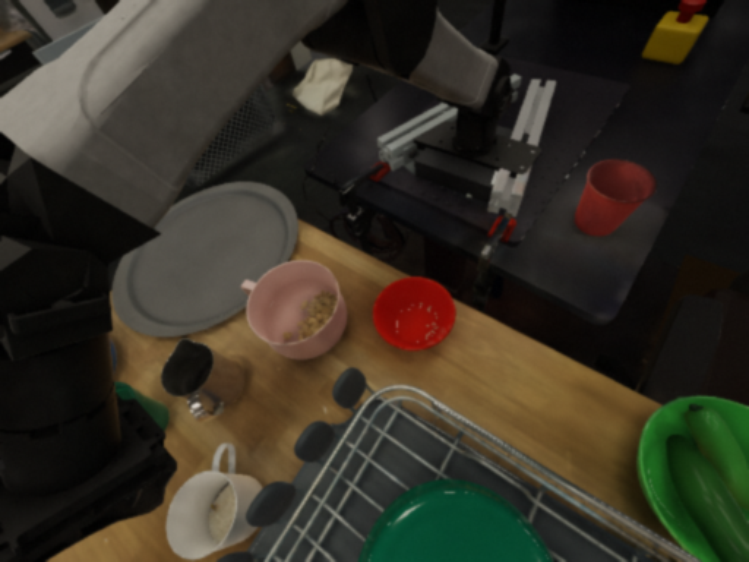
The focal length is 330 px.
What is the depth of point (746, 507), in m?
0.329
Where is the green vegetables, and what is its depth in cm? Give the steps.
Pixel: (724, 542)
Endpoints: (686, 513), (726, 487)
Size in the image = √((726 - 686)² + (513 - 487)²) = 48 px
True size ≈ 4.4 cm
Depth = focal length · true size / size in the image = 330 · 4.4 / 48 = 30.3 cm
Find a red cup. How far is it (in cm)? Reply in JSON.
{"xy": [604, 183], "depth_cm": 48.1}
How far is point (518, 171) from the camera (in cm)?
50.3
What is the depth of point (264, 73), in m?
0.184
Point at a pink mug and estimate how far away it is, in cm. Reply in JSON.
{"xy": [294, 284], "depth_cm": 51.9}
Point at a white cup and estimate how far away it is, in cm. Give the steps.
Pixel: (186, 540)
Endpoints: (186, 481), (247, 538)
Size in the image = √((247 - 186)² + (538 - 481)²) = 83 px
True size ≈ 9.3 cm
Depth = focal length · true size / size in the image = 330 · 9.3 / 83 = 37.0 cm
